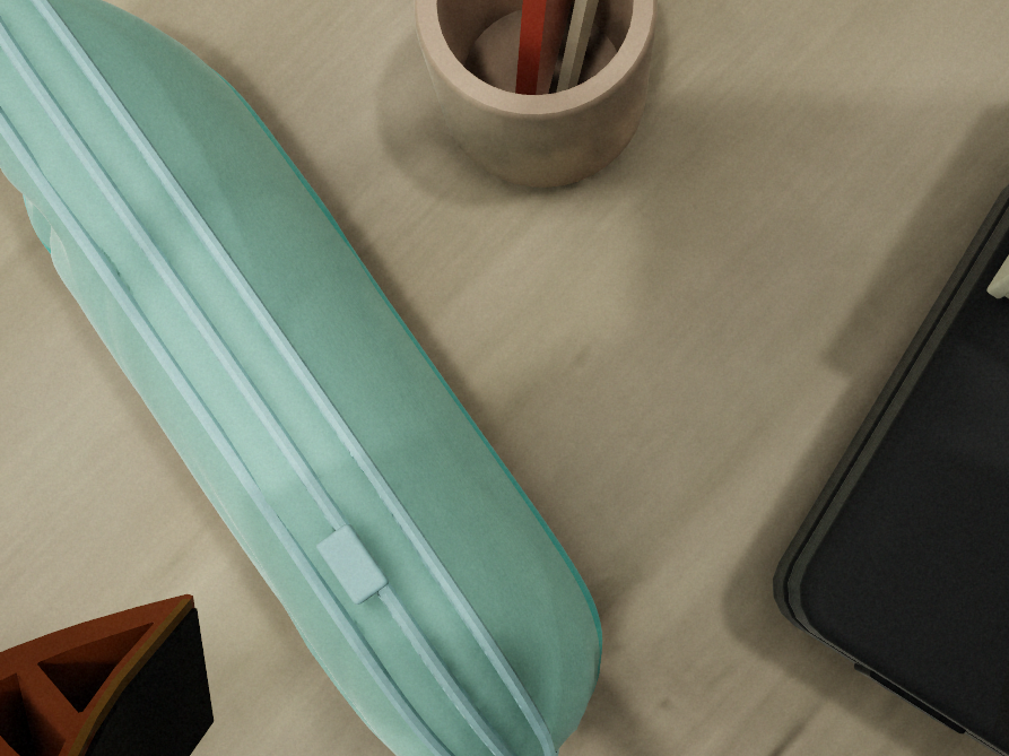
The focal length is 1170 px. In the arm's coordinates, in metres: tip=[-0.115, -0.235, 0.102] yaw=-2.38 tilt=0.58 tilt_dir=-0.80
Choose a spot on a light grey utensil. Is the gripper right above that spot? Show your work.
Light grey utensil: pixel (570, 80)
Spot straight below the gripper: (595, 611)
Gap right in the image: about -0.006 m
Gap up in the image: about 0.138 m
Image right, in the arm's axes = (cos(yaw), sin(yaw)) = (cos(-2.38), sin(-2.38)) = (-0.724, -0.690)
Image up, in the arm's axes = (-sin(yaw), cos(yaw)) = (0.690, -0.724)
Move = gap right * image right + gap up * image up = -0.006 * (-0.724, -0.690) + 0.138 * (0.690, -0.724) = (0.100, -0.096) m
Target = tip + move = (-0.115, -0.235) + (0.100, -0.096) = (-0.015, -0.331) m
Distance to move = sqrt(0.100^2 + (-0.096)^2) = 0.139 m
Lined up (within 0.02 m)? 0.139 >= 0.02, so no
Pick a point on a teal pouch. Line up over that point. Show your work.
Teal pouch: pixel (110, 185)
Spot straight below the gripper: (595, 611)
Gap right in the image: about -0.101 m
Gap up in the image: about 0.092 m
Image right, in the arm's axes = (cos(yaw), sin(yaw)) = (cos(-2.38), sin(-2.38)) = (-0.724, -0.690)
Image up, in the arm's axes = (-sin(yaw), cos(yaw)) = (0.690, -0.724)
Move = gap right * image right + gap up * image up = -0.101 * (-0.724, -0.690) + 0.092 * (0.690, -0.724) = (0.137, 0.003) m
Target = tip + move = (-0.115, -0.235) + (0.137, 0.003) = (0.022, -0.232) m
Distance to move = sqrt(0.137^2 + 0.003^2) = 0.137 m
Lined up before the move (within 0.02 m)? 0.137 >= 0.02, so no
